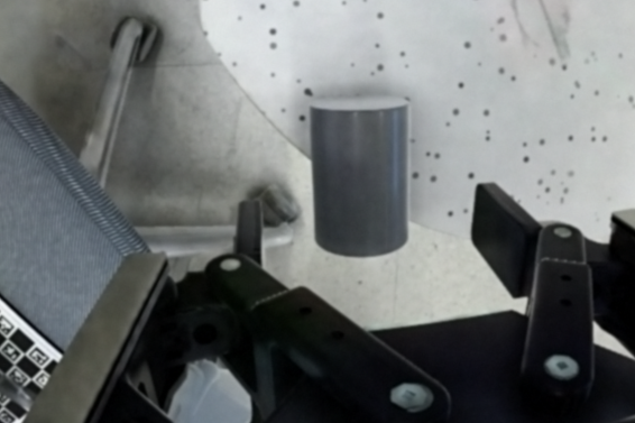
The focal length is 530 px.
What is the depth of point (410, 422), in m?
0.064
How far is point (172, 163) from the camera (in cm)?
84.0
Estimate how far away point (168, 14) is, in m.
0.786
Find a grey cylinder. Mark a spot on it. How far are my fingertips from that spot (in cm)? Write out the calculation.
Where the fingertips would meet: at (367, 209), depth: about 16.9 cm
Grey cylinder: at (361, 130), depth: about 20.1 cm
Ahead = object depth - fingertip depth = 20.1 - 16.9 = 3.2 cm
Right of the fingertips: about 0.4 cm
Down from the fingertips: about -2.6 cm
Total distance = sqrt(ahead^2 + right^2 + down^2) = sqrt(3.2^2 + 0.4^2 + (-2.6)^2) = 4.1 cm
